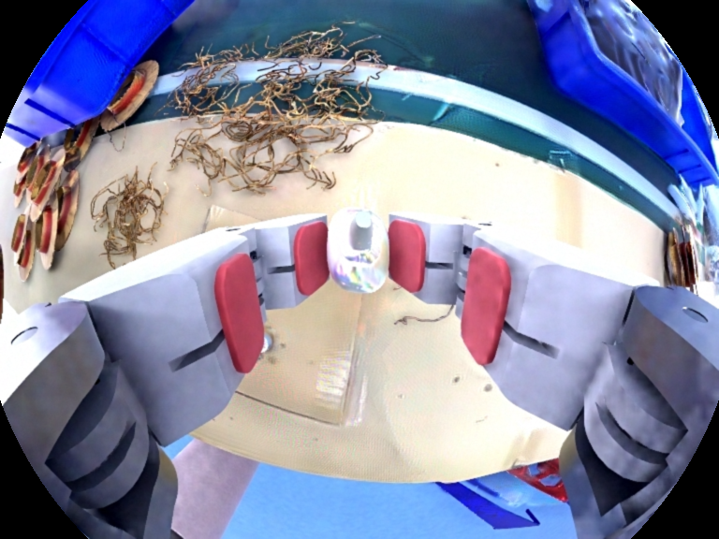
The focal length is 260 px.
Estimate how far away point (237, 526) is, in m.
0.934
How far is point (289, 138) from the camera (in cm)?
22.3
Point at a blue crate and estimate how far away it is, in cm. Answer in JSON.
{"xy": [575, 79], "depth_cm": 22.7}
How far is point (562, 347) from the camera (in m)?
0.042
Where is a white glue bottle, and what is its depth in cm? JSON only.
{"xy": [362, 227], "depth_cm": 6.4}
